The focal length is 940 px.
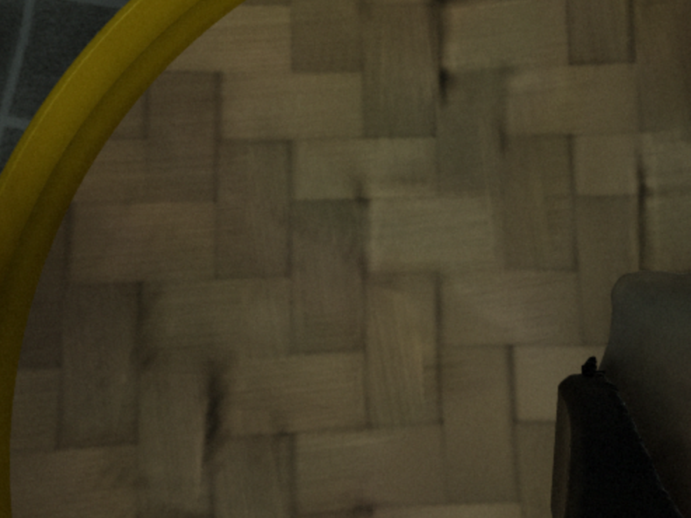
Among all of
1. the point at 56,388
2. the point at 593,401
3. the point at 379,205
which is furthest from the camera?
the point at 379,205

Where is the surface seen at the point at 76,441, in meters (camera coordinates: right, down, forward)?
(-0.047, 0.032, 0.163)

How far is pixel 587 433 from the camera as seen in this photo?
99 millimetres

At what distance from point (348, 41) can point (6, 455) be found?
100 mm

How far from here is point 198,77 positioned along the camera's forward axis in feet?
0.589

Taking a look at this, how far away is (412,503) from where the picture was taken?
0.568ft

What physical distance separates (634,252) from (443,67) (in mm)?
53

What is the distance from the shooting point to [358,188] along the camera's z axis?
0.184 metres

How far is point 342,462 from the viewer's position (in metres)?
0.173

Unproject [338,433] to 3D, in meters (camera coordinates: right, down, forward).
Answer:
(-0.001, 0.032, 0.175)

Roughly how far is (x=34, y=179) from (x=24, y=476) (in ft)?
0.171

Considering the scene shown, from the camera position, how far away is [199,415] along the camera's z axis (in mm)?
170

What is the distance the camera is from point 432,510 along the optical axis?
17.3 cm

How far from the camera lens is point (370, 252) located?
0.183 m

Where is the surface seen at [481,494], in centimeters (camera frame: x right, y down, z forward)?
(2.5, 4.4, 17.5)

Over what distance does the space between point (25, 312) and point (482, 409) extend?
3.41 inches

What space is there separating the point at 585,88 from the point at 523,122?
1.4 cm

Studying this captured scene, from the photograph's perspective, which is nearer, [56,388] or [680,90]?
[56,388]

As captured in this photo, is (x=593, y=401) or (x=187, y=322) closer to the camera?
(x=593, y=401)

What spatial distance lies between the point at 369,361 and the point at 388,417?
11mm

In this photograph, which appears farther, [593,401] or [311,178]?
[311,178]

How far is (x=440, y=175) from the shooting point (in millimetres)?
186

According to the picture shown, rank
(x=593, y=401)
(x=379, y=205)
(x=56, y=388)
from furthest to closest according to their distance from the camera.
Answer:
(x=379, y=205) > (x=56, y=388) > (x=593, y=401)
